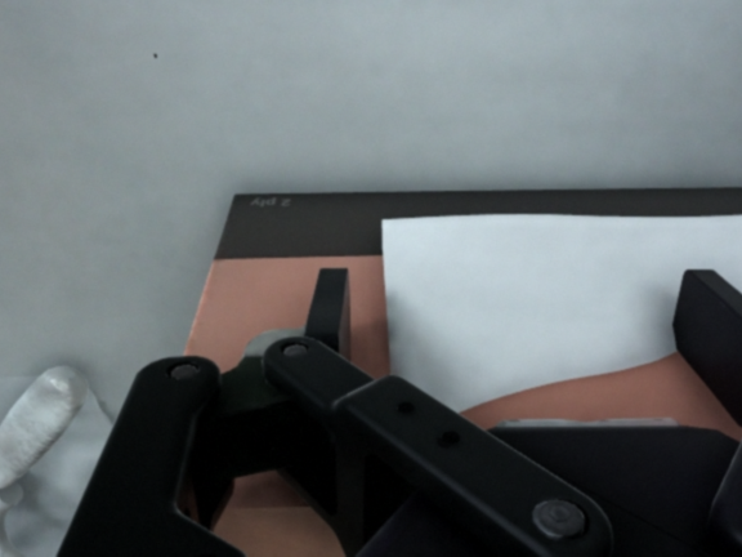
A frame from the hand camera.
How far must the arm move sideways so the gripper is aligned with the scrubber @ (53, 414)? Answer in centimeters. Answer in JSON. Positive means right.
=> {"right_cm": -17.6}
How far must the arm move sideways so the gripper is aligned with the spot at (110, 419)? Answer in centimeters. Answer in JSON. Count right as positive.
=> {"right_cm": -16.4}
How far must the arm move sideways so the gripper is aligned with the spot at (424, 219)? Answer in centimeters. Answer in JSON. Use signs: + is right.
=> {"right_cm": -2.1}
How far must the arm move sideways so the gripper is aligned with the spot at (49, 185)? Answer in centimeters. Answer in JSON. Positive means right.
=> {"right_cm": -14.8}
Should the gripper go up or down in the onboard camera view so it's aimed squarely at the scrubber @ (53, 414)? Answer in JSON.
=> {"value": "down"}
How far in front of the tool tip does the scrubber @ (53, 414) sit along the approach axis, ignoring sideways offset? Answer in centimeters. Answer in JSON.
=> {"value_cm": 6.7}
